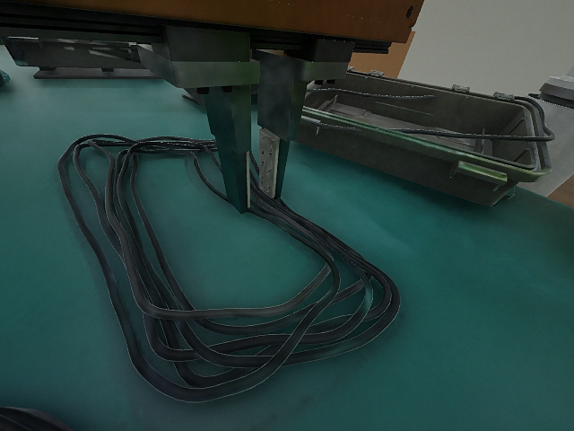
[request] If I'm looking through this camera, how far away is point (41, 28) (centimeters)? Answer in JSON.
[reply] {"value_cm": 3.9}
[request] Point (494, 145) and point (181, 4): distance (centimeters)? Answer in JSON.
[reply] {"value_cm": 23.6}
[request] What is the depth value of point (170, 43) (centimeters)? Answer in JSON.
[reply] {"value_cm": 4.9}
[request] Point (170, 43) to point (41, 28), how far (centimeters)? Answer in JSON.
[reply] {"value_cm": 2.3}
[request] From the camera's point of view, is point (215, 148) or point (364, 276) farther away? Answer in JSON.
[reply] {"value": "point (215, 148)"}
[request] Range to point (181, 4) (centimeters)? Answer in JSON.
[reply] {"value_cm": 4.5}
